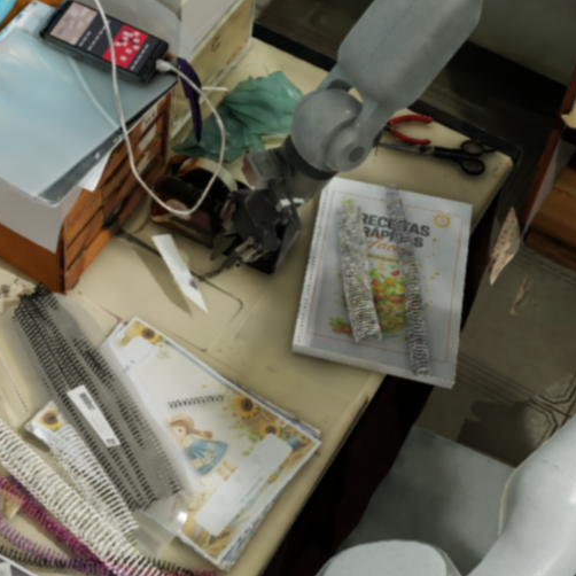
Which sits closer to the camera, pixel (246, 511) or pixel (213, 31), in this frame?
Pixel (246, 511).
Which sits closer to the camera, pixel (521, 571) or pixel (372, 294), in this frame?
Pixel (521, 571).
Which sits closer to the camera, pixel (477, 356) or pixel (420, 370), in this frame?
Pixel (420, 370).
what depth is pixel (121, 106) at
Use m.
About 1.81 metres.
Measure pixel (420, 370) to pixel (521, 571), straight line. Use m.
About 0.78 metres.
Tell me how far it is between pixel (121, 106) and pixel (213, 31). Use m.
About 0.30 metres.
